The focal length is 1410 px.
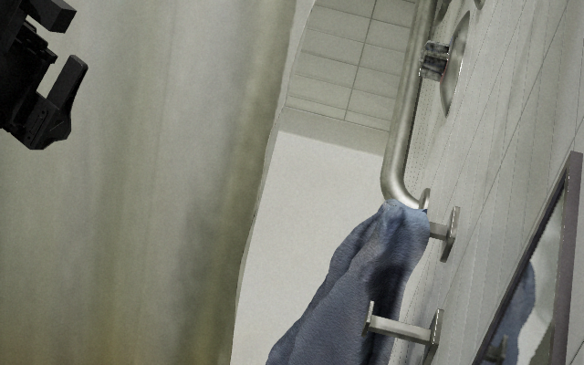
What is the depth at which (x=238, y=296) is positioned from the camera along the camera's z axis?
238.4 centimetres

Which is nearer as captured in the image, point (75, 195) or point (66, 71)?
point (66, 71)

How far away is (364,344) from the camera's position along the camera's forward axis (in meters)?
1.78

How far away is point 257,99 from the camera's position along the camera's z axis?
6.727ft

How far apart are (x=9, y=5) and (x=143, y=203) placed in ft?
3.36

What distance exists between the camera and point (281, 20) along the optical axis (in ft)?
6.35

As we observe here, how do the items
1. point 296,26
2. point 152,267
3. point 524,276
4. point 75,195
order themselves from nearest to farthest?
point 524,276 → point 296,26 → point 75,195 → point 152,267

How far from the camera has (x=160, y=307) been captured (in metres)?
2.34

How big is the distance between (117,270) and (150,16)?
59.3cm

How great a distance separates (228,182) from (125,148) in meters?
0.16

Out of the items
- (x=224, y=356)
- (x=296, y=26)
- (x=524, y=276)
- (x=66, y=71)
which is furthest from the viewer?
(x=224, y=356)

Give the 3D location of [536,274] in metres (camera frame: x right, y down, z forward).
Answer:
(0.178, 0.067, 1.027)

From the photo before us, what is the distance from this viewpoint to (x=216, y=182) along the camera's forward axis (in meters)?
2.08

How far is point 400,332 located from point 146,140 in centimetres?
69.9

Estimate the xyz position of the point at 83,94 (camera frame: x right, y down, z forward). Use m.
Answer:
(-0.292, -0.123, 1.971)

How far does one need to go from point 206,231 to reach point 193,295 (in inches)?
6.94

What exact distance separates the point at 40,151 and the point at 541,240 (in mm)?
1285

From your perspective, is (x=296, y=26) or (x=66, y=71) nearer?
(x=66, y=71)

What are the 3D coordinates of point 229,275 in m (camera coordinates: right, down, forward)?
(-0.107, 0.158, 2.408)

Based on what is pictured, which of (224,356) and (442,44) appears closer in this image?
(442,44)

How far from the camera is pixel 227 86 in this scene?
75.46 inches

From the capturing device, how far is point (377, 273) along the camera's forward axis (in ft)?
5.59

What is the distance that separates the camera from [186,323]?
93.28 inches
